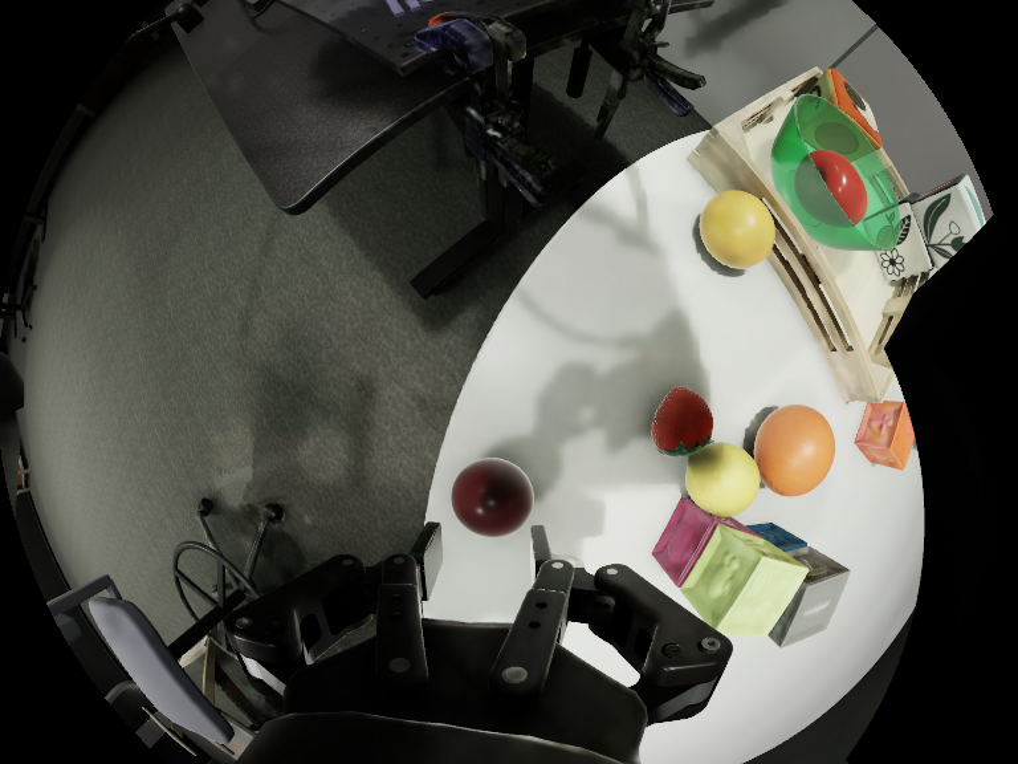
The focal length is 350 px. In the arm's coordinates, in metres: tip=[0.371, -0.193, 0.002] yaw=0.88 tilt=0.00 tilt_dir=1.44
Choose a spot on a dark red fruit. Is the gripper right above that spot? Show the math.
Dark red fruit: at (477, 492)
Where the gripper would land: (488, 514)
Offset right in the picture ≈ -0.007 m
Offset up in the picture ≈ 0.012 m
Picture right, in the arm's axes = (cos(yaw), sin(yaw)) = (cos(0.88), sin(0.88)) = (0.637, 0.771)
Picture up, in the arm's axes = (-sin(yaw), cos(yaw)) = (-0.771, 0.637)
Move = offset right × picture right + offset up × picture up = -0.007 × (0.637, 0.771) + 0.012 × (-0.771, 0.637) = (-0.014, 0.002) m
Target = tip + move = (0.371, -0.193) + (-0.014, 0.002) = (0.357, -0.191) m
Length of the move = √((-0.014)² + 0.002²) = 0.014 m
Lined up (within 0.02 m)? 0.014 < 0.02, so yes
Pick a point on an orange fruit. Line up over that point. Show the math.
Orange fruit: at (785, 448)
Where the gripper would land: (488, 514)
Offset right in the picture ≈ 0.203 m
Offset up in the picture ≈ 0.029 m
Picture right, in the arm's axes = (cos(yaw), sin(yaw)) = (cos(0.88), sin(0.88)) = (0.637, 0.771)
Picture up, in the arm's axes = (-sin(yaw), cos(yaw)) = (-0.771, 0.637)
Move = offset right × picture right + offset up × picture up = 0.203 × (0.637, 0.771) + 0.029 × (-0.771, 0.637) = (0.107, 0.175) m
Target = tip + move = (0.371, -0.193) + (0.107, 0.175) = (0.478, -0.018) m
Length of the move = √(0.107² + 0.175²) = 0.205 m
Lined up before the move (within 0.02 m)? 0.205 ≥ 0.02, so no
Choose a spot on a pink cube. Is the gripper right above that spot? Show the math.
Pink cube: at (671, 557)
Where the gripper would land: (488, 514)
Offset right in the picture ≈ 0.132 m
Offset up in the picture ≈ -0.056 m
Picture right, in the arm's axes = (cos(yaw), sin(yaw)) = (cos(0.88), sin(0.88)) = (0.637, 0.771)
Picture up, in the arm's axes = (-sin(yaw), cos(yaw)) = (-0.771, 0.637)
Move = offset right × picture right + offset up × picture up = 0.132 × (0.637, 0.771) + (-0.056) × (-0.771, 0.637) = (0.127, 0.066) m
Target = tip + move = (0.371, -0.193) + (0.127, 0.066) = (0.498, -0.127) m
Length of the move = √(0.127² + 0.066²) = 0.143 m
Lined up (within 0.02 m)? 0.143 ≥ 0.02, so no
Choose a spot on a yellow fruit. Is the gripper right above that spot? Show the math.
Yellow fruit: at (741, 235)
Where the gripper would land: (488, 514)
Offset right in the picture ≈ 0.172 m
Offset up in the picture ≈ 0.176 m
Picture right, in the arm's axes = (cos(yaw), sin(yaw)) = (cos(0.88), sin(0.88)) = (0.637, 0.771)
Picture up, in the arm's axes = (-sin(yaw), cos(yaw)) = (-0.771, 0.637)
Move = offset right × picture right + offset up × picture up = 0.172 × (0.637, 0.771) + 0.176 × (-0.771, 0.637) = (-0.026, 0.245) m
Target = tip + move = (0.371, -0.193) + (-0.026, 0.245) = (0.345, 0.052) m
Length of the move = √((-0.026)² + 0.245²) = 0.246 m
Lined up (within 0.02 m)? 0.246 ≥ 0.02, so no
